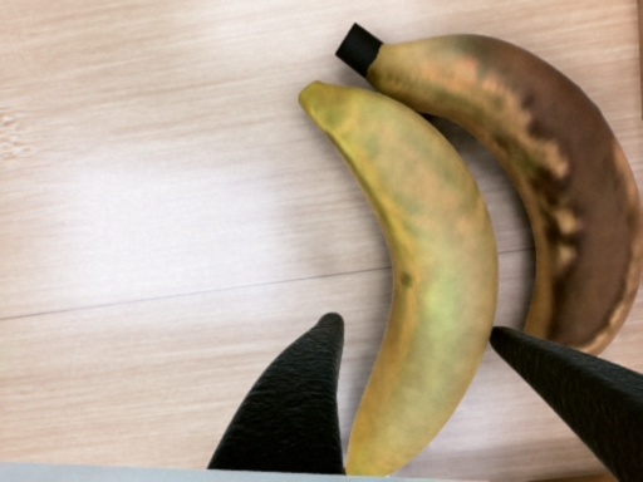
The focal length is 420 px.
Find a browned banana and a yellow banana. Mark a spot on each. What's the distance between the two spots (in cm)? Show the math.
Browned banana: at (578, 222), depth ≈ 14.2 cm
Yellow banana: at (436, 321), depth ≈ 14.4 cm
Gap in the image plane ≈ 5.8 cm
Depth gap = 14.4 − 14.2 = 0.2 cm
Distance = √(gap in the image plane² + depth gap²) = √(5.8² + 0.2²) = 5.8 cm
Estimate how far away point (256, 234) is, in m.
0.180
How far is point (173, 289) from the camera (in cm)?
18.5
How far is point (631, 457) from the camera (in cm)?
8.5
